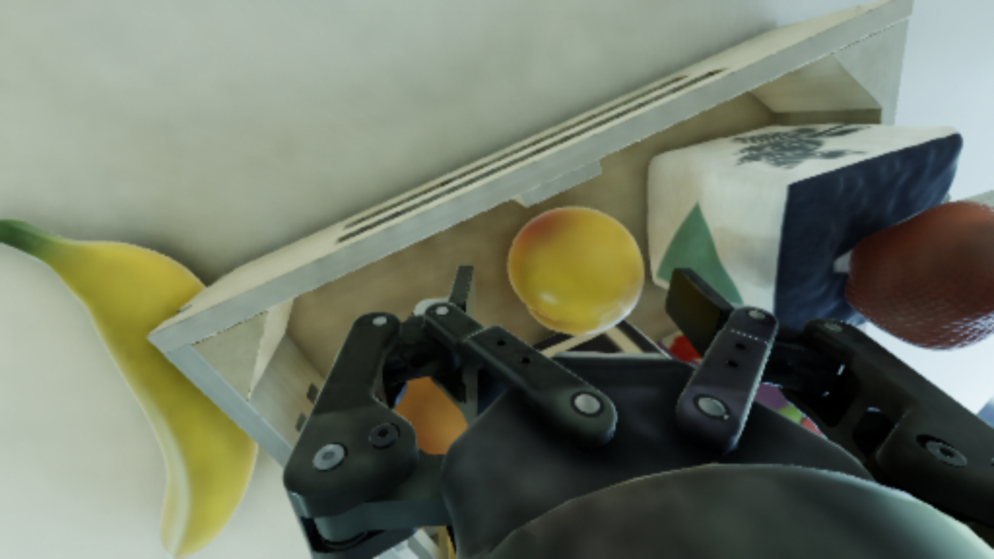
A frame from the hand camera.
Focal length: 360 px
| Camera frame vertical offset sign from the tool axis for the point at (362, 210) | up |
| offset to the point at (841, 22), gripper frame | 9.4cm right, 10.1cm up, 0.8cm forward |
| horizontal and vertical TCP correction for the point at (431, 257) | 6.6cm left, 0.4cm up |
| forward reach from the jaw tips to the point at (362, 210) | 0.8cm |
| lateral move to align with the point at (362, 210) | 9.7cm left |
